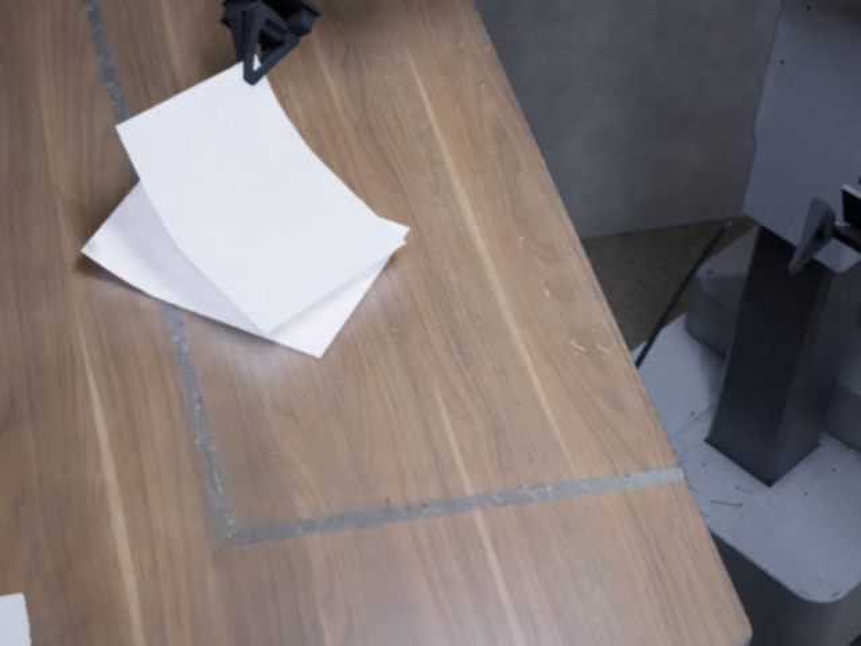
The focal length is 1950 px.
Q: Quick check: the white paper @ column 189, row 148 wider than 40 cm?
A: No.
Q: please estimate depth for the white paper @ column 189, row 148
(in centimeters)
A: About 209 cm.
